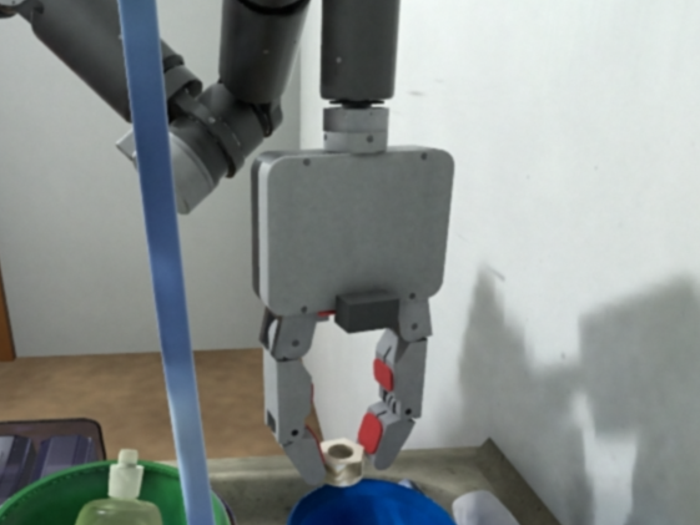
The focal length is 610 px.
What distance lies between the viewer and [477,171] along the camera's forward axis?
826 mm

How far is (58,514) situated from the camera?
51.1 cm

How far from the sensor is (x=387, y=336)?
523mm

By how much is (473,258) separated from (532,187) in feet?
0.557

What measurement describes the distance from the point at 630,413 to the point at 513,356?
19.4 centimetres

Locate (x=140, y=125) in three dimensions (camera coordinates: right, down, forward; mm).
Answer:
(-32, -21, 92)

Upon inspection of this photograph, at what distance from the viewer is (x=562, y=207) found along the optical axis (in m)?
0.637

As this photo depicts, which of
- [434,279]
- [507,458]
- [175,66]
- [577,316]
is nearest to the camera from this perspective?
[434,279]

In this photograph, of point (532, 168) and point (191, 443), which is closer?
point (191, 443)

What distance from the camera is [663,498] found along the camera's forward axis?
0.508 meters

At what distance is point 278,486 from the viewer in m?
0.724

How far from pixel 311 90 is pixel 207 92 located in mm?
1815

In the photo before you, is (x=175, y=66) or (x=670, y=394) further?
(x=175, y=66)

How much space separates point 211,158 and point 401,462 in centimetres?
44.7

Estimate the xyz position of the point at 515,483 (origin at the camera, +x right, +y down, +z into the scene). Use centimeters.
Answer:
(18.7, 25.5, 71.7)

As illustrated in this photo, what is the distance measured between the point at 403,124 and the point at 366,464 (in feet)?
2.095

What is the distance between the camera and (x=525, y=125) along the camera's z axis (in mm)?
699

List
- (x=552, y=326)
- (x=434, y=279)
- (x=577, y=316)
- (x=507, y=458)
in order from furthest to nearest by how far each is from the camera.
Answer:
(x=507, y=458) → (x=552, y=326) → (x=577, y=316) → (x=434, y=279)

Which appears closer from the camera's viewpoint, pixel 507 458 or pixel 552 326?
pixel 552 326

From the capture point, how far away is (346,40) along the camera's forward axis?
1.338 feet

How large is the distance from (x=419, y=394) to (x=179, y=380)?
0.430 meters

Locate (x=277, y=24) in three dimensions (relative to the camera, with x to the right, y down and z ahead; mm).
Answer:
(-55, -171, 455)

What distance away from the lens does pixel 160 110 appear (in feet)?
0.303
